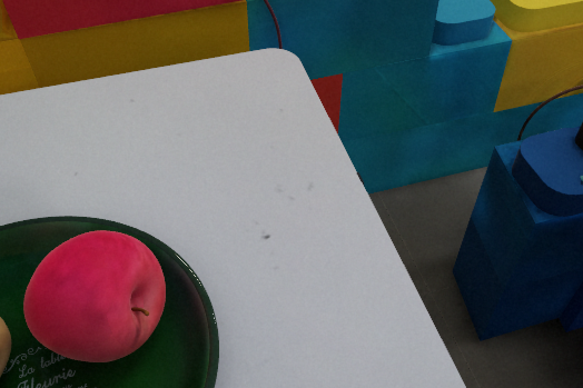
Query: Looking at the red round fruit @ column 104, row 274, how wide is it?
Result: 7.5 centimeters
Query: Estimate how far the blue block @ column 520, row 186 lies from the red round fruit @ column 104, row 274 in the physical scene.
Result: 65.8 centimeters
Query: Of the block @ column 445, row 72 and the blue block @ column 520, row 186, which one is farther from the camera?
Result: the block
